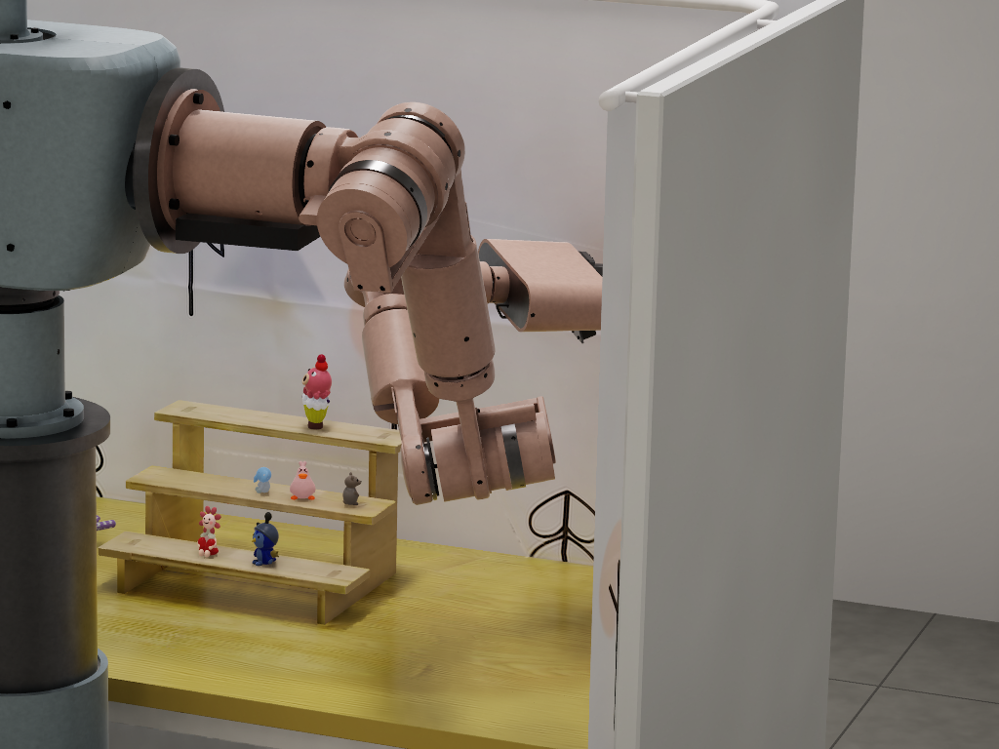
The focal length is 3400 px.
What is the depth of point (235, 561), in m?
3.632
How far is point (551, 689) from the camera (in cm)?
341.4
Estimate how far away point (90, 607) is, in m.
3.212
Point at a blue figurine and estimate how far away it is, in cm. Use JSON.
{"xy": [269, 532], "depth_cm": 360.8}
